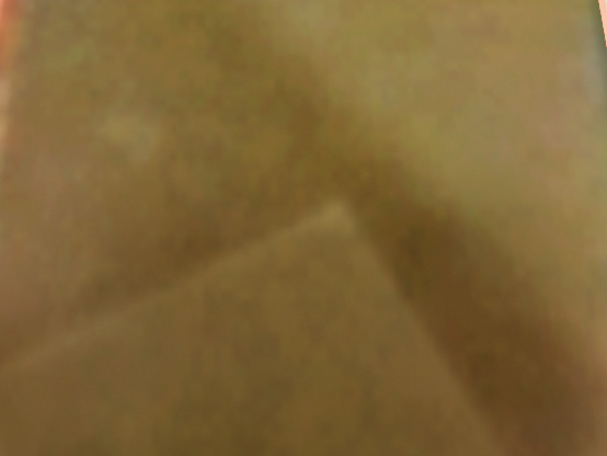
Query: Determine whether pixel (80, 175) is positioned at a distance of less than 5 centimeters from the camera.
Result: no
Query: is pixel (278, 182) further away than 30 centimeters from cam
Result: no
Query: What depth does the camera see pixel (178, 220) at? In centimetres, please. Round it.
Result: 11
